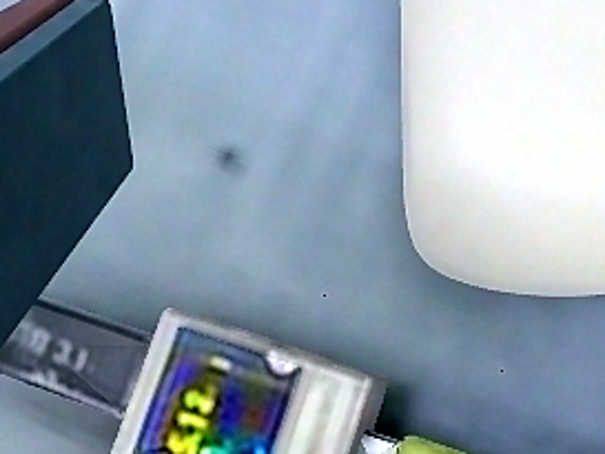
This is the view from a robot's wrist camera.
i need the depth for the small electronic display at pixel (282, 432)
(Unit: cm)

Estimated at 15.8 cm.

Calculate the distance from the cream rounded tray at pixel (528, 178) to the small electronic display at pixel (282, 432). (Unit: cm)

About 5.7 cm apart.

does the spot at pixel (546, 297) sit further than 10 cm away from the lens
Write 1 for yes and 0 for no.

1

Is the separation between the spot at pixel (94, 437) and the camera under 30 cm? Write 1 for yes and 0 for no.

1

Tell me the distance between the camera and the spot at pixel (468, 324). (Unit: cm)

About 16.4 cm from the camera.

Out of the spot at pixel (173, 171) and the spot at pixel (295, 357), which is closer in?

The spot at pixel (295, 357), by the look of it.

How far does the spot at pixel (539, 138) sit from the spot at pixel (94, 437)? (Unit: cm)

Straight line: 9.6 cm.

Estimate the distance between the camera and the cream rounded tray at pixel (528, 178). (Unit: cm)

Close to 14.7 cm.

